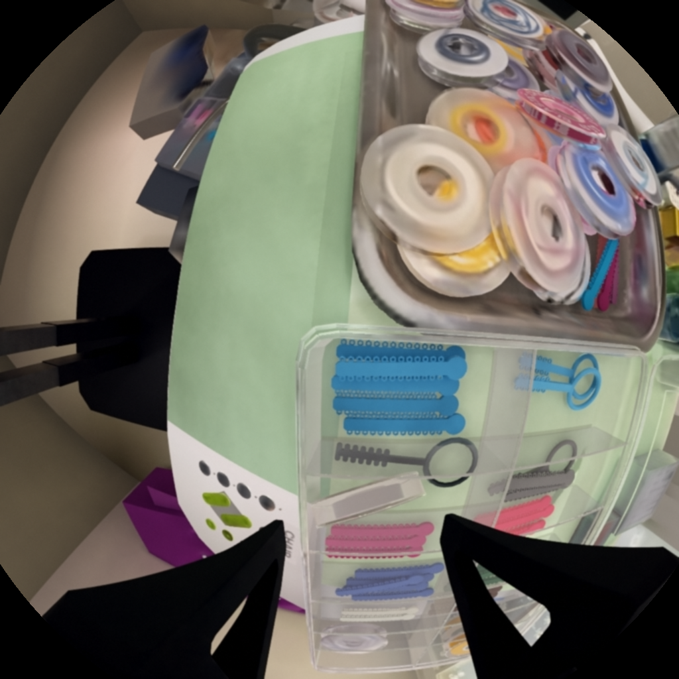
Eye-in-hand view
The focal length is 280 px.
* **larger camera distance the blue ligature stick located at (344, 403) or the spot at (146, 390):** The spot at (146, 390)
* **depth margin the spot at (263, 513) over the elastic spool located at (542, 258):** 0.07 m
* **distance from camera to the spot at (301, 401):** 0.09 m
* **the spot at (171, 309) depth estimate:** 0.75 m
